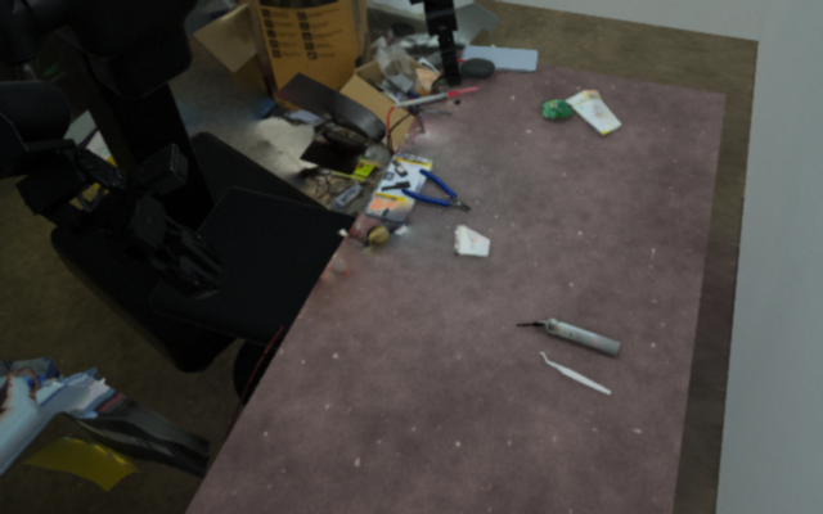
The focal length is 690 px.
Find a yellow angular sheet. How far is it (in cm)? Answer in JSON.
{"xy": [102, 460], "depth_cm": 135.4}
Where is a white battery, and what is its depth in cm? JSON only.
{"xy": [593, 108], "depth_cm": 134.5}
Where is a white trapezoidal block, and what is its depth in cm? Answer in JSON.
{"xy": [475, 244], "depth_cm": 114.7}
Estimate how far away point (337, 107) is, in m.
1.492
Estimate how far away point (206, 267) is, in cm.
99.7
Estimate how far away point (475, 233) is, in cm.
116.3
